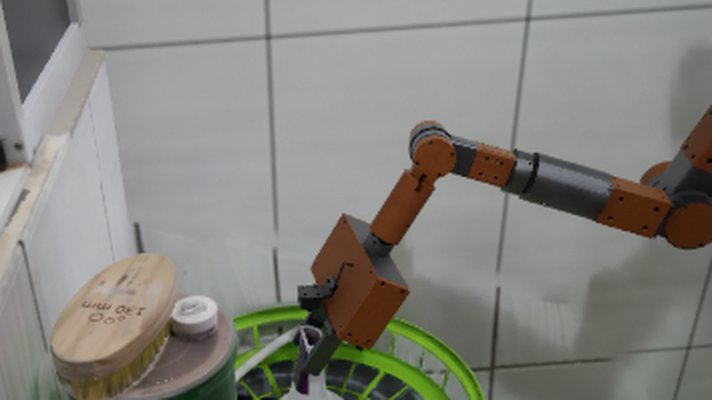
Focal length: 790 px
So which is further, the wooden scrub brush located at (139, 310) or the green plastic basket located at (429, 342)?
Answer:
the green plastic basket
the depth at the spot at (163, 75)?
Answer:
102.9 centimeters
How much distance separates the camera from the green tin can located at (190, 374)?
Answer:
52.8 centimeters
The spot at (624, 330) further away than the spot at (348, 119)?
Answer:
yes
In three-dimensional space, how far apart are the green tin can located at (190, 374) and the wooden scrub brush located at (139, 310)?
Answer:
5.6 centimeters
